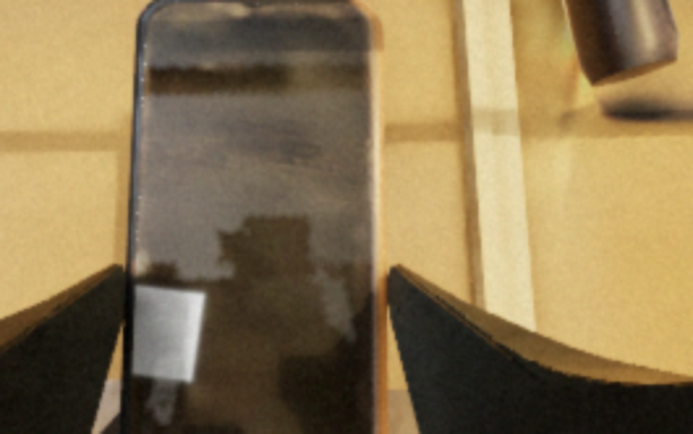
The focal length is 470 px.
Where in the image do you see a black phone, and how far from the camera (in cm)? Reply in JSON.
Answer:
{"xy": [273, 296], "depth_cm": 14.6}

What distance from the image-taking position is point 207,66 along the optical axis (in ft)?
0.480

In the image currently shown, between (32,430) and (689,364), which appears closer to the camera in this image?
(32,430)

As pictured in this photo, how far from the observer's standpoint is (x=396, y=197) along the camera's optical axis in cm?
23.9

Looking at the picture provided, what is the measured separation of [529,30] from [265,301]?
0.650 ft

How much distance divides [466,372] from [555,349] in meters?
0.020

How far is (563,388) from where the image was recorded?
7.5 centimetres

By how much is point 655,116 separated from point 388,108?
131 millimetres

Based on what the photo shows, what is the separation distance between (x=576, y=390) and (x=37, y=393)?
95 mm

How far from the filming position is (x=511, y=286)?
238mm

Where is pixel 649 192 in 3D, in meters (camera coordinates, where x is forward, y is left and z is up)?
(0.259, -0.141, 0.013)

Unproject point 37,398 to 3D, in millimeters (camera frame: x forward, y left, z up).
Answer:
(87, 63, -37)

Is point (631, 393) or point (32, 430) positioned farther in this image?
point (32, 430)

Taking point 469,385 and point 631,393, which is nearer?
point 631,393

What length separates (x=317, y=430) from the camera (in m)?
0.146

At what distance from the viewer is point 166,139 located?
0.142 metres

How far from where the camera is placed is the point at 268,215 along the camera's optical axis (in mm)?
147

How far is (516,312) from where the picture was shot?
238 millimetres
